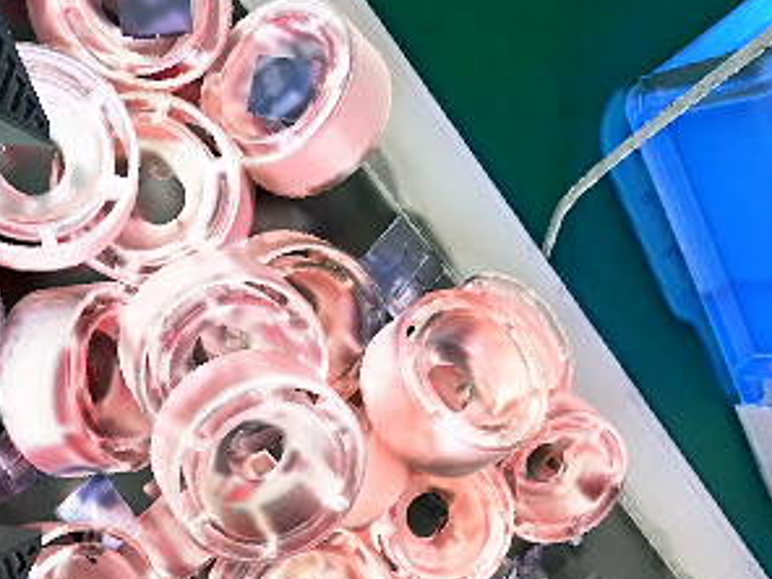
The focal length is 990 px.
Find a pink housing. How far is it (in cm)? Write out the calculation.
Location: (259, 522)
Edge pixels: (180, 382), (330, 533)
Size in the image = sqrt((330 - 180)^2 + (533 - 382)^2) = 213 px
True size: about 6.0 cm
Depth = focal length * true size / size in the image = 990 * 6.0 / 213 = 27.9 cm
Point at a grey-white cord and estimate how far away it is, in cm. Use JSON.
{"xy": [702, 89], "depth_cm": 27.8}
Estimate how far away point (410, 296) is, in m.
0.330
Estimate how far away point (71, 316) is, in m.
0.268
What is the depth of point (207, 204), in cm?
28.4
